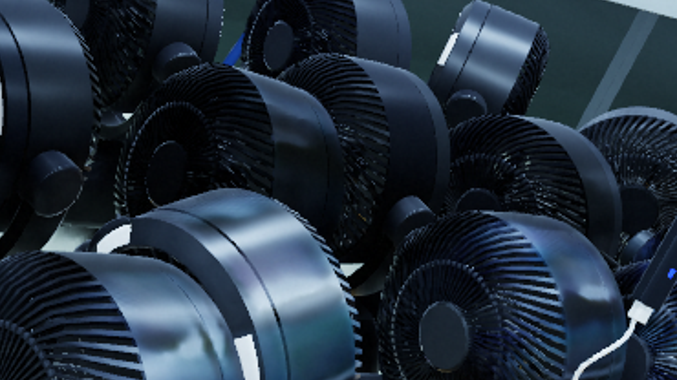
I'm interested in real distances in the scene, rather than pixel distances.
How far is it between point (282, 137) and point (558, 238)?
0.213m

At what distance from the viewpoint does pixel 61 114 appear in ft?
3.314

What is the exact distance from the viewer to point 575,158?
1.259 metres

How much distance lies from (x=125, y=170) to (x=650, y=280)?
414mm

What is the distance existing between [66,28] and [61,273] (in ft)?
1.089

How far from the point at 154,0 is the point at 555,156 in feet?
1.213

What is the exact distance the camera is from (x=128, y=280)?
0.762 metres

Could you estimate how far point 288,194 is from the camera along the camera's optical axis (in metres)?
1.053

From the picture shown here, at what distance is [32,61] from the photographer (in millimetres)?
998

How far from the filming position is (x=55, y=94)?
100.7 cm

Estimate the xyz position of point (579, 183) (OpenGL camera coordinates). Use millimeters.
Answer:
(203, 6, -1244)

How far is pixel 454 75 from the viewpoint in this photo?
1524 millimetres

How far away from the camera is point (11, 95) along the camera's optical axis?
3.216ft

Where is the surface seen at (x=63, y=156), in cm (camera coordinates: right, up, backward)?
(-19.0, 2.3, -101.1)

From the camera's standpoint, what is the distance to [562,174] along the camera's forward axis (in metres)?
1.241

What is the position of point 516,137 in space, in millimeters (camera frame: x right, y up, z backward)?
(153, 45, -1261)

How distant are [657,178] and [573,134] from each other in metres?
0.176
